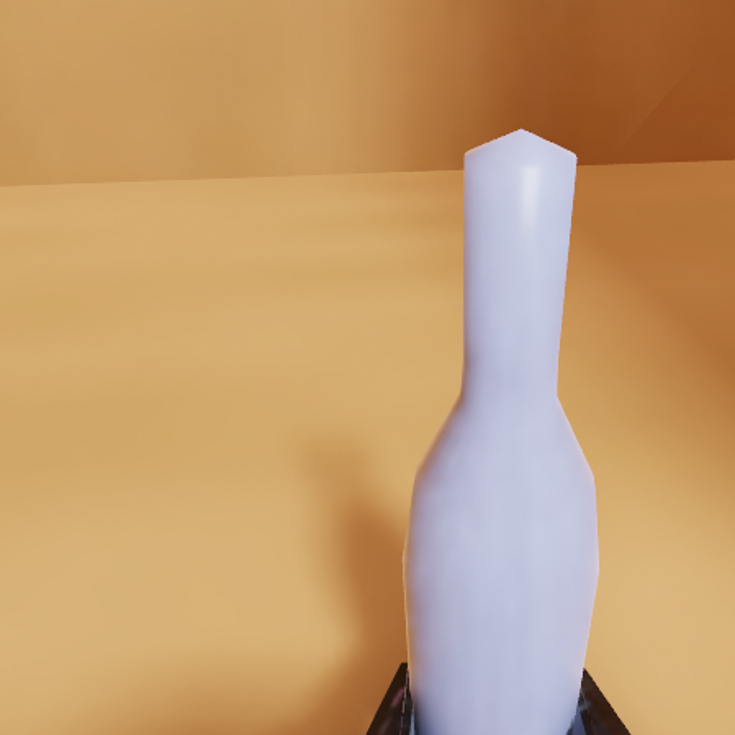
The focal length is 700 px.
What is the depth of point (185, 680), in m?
0.139
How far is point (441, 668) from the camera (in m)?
0.083
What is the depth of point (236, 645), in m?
0.146
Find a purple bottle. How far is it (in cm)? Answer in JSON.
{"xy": [501, 614], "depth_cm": 7.4}
